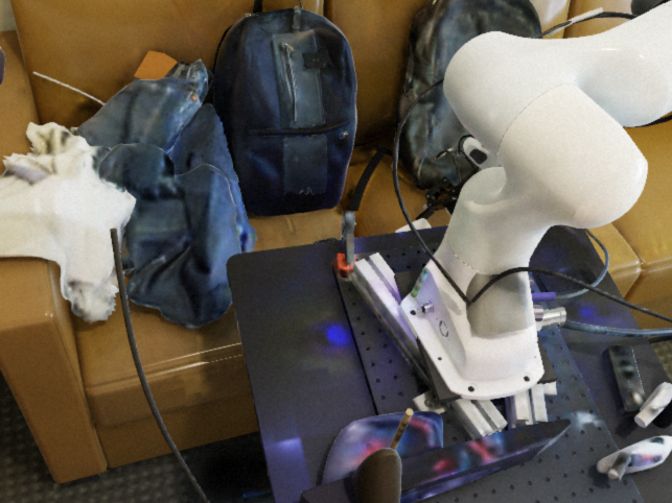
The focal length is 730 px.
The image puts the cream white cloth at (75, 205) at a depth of 1.20 metres.
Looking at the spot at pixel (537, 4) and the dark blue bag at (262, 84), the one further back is the spot at pixel (537, 4).
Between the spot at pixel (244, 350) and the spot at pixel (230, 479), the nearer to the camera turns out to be the spot at pixel (244, 350).
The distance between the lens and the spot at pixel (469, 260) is 0.89 metres.
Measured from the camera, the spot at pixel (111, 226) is 1.23 metres away.
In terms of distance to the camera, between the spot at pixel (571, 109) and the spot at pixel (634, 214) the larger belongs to the spot at pixel (634, 214).
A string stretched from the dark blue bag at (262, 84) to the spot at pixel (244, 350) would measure 0.58 metres.
